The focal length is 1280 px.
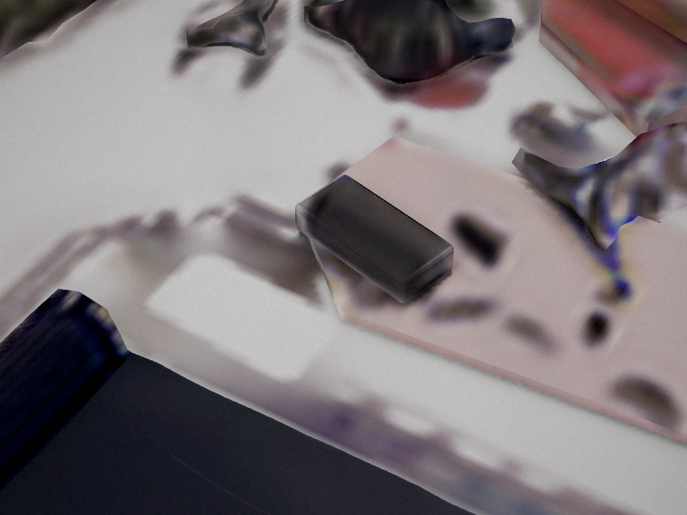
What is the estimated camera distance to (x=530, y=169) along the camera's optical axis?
3.291 ft

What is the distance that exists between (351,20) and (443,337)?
366 mm

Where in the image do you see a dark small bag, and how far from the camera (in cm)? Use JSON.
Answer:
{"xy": [402, 32], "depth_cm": 111.8}

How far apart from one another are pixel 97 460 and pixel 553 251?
372mm

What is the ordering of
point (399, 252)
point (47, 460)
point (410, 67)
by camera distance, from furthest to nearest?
point (410, 67)
point (399, 252)
point (47, 460)

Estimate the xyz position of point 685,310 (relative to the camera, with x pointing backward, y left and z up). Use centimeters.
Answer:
(-91.7, -24.4, -3.8)

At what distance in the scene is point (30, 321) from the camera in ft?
2.801

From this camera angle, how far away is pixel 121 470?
0.792 m

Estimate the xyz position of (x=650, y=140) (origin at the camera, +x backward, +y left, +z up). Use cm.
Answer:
(-100.0, -24.0, 9.1)

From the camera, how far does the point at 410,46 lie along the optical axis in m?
1.117

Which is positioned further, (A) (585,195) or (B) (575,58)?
(B) (575,58)

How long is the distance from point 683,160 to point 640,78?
12.0cm

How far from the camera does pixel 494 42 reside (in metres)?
1.147

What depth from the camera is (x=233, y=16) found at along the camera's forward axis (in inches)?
45.33

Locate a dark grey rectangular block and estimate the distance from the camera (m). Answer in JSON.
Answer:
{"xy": [386, 257], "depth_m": 0.916}

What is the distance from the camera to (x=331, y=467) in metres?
0.798

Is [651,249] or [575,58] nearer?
[651,249]

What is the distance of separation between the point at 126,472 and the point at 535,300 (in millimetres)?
317

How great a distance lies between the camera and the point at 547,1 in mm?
1180
